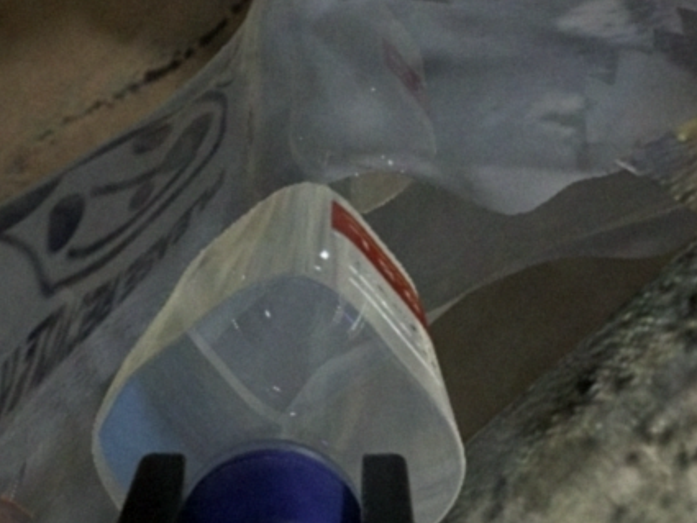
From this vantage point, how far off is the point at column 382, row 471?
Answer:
around 0.171m
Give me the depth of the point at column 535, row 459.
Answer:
around 0.235m
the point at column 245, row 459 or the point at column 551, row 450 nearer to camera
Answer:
the point at column 245, row 459
